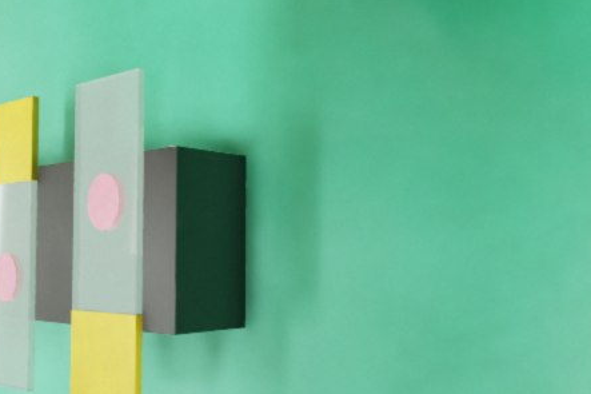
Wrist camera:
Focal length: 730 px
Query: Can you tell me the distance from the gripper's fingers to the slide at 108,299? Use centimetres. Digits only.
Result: 2.0
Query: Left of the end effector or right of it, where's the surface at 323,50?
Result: right
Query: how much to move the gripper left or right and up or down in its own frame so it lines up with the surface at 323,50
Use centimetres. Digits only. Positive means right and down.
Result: (6.1, -4.0)
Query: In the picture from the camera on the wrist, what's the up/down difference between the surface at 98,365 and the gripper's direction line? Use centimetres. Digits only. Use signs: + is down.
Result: 2.9
